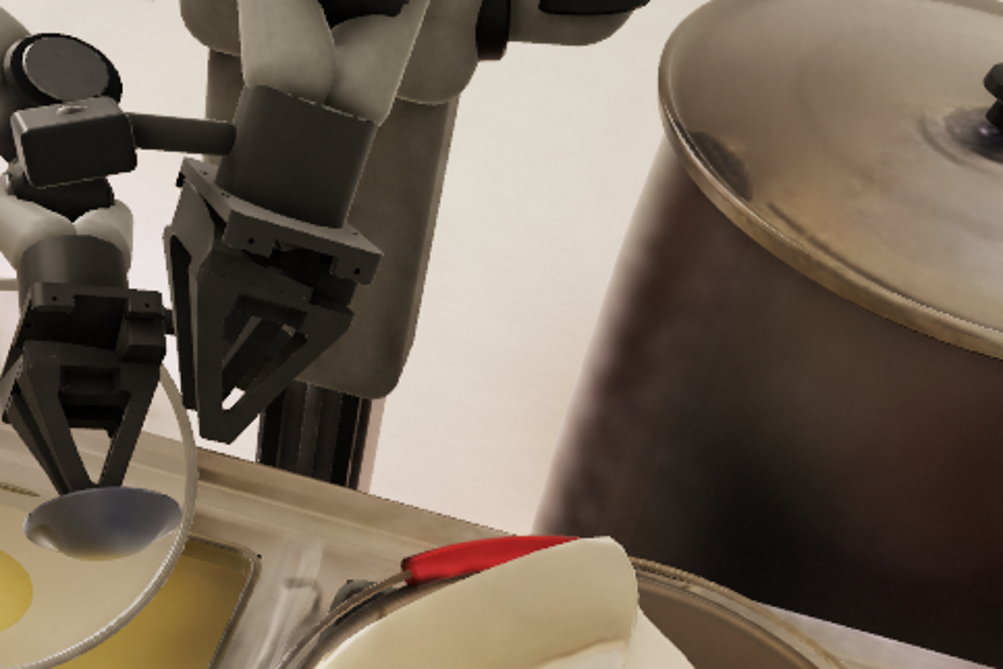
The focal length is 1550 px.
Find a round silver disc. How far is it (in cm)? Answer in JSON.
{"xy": [86, 520], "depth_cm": 73.0}
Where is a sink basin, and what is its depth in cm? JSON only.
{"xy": [196, 549], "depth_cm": 96.2}
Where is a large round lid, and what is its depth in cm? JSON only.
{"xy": [837, 123], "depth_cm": 98.6}
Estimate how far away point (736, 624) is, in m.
0.801
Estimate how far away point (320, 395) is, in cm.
138.0
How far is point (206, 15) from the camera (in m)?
0.990
